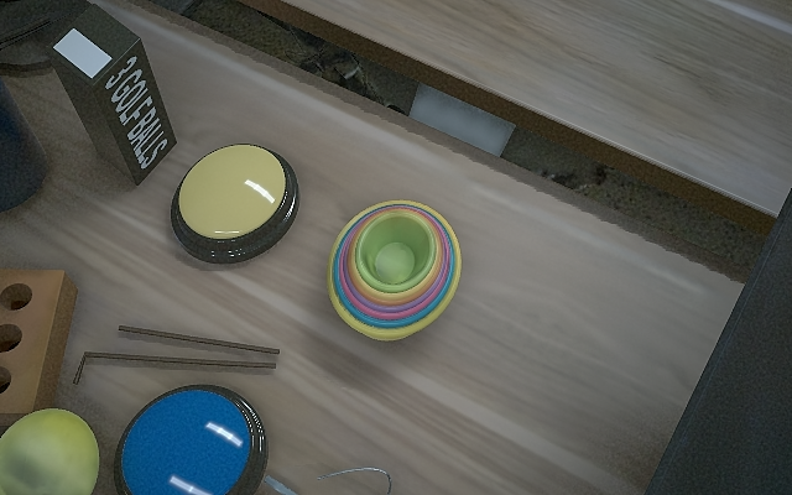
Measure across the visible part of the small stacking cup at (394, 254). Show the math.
Real size ≈ 5.7 cm
Endpoints: (350, 254), (440, 254)
Size in pixels = 440 - 350 = 90 px
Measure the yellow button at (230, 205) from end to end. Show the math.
Real size ≈ 9.6 cm
Endpoints: (174, 234), (294, 174)
Size in pixels = √((294 - 174)² + (234 - 174)²) = 134 px
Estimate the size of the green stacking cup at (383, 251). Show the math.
Real size ≈ 5.2 cm
Endpoints: (355, 251), (436, 251)
Size in pixels = 436 - 355 = 81 px
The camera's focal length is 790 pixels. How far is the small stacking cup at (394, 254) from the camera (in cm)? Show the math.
Distance from the camera = focal length · real size / size in pixels = 790 · 5.7 / 90 = 50.0 cm
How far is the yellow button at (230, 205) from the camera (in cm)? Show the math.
Distance from the camera = focal length · real size / size in pixels = 790 · 9.6 / 134 = 56.6 cm
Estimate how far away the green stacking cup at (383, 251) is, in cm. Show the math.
Distance from the camera = focal length · real size / size in pixels = 790 · 5.2 / 81 = 50.7 cm
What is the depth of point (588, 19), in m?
0.616
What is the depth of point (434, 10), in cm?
61.3
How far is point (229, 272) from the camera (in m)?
0.560
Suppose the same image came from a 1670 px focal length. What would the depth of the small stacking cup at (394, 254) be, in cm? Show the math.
Distance from the camera = focal length · real size / size in pixels = 1670 · 5.7 / 90 = 105.8 cm
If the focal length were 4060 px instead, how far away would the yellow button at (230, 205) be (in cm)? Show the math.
Distance from the camera = focal length · real size / size in pixels = 4060 · 9.6 / 134 = 290.9 cm
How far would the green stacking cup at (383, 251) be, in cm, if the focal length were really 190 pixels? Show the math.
Distance from the camera = focal length · real size / size in pixels = 190 · 5.2 / 81 = 12.2 cm
